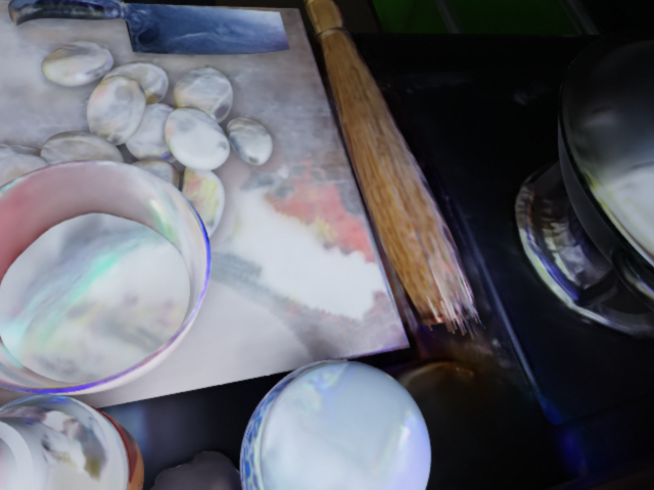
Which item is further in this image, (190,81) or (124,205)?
(190,81)

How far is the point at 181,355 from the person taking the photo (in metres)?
0.383

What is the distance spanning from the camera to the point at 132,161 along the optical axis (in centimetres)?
45.4

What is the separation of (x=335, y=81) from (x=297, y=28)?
0.103 meters

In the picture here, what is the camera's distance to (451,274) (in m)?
0.450

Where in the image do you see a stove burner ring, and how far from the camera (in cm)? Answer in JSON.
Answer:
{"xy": [530, 238], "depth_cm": 51.4}

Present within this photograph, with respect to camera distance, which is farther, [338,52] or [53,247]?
[338,52]

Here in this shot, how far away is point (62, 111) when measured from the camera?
46.3cm

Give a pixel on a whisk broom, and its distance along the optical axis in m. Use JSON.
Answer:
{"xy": [403, 214], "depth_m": 0.461}

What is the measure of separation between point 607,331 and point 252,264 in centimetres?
36.5

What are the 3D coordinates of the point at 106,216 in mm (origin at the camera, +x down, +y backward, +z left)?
(-22, -372, 173)

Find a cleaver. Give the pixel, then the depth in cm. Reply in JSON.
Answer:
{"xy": [189, 37], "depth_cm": 53.6}

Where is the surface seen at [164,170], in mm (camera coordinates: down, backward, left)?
(-68, -437, 150)

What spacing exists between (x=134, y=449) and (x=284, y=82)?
403 mm

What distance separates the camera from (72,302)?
34.1cm

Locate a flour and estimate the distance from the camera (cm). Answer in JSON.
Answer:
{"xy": [78, 295], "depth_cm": 34.5}

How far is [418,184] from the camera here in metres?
0.486

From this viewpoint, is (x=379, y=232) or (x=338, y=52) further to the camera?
(x=338, y=52)

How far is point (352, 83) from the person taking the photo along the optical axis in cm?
53.5

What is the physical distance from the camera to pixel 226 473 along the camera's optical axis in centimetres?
34.3

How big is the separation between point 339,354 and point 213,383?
0.356 ft
